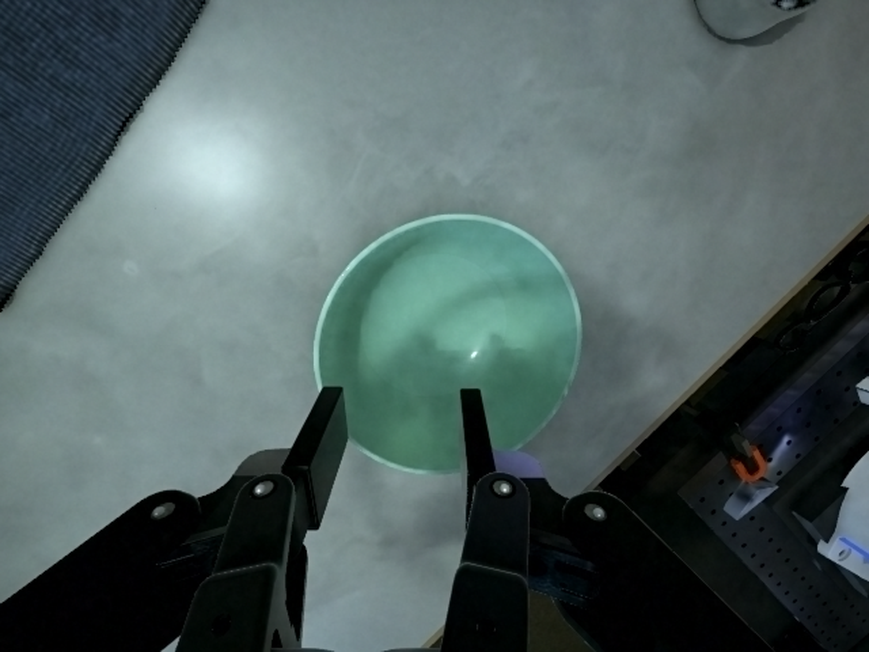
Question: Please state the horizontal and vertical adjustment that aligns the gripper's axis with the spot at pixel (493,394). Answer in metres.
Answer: 0.054 to the right and 0.067 down

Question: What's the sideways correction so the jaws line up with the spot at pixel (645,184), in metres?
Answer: 0.169 to the right

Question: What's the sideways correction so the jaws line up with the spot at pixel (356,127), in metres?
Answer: 0.036 to the left

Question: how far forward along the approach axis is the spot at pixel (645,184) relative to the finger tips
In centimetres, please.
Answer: 18.9

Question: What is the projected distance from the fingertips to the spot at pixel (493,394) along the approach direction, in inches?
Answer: 4.7

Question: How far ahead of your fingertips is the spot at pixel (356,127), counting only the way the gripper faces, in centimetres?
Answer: 15.0

